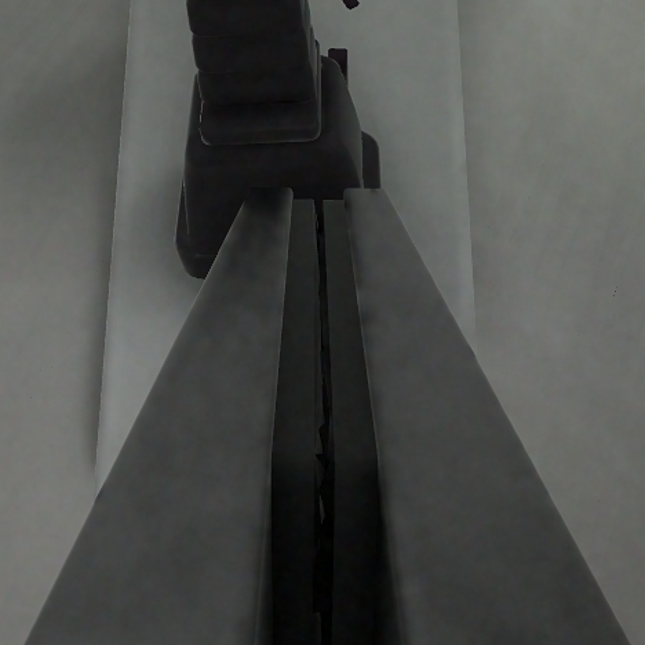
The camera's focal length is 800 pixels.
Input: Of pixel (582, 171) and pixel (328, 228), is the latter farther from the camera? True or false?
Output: false
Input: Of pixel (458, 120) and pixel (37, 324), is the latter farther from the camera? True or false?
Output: true
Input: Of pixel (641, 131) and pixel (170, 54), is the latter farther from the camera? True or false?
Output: false
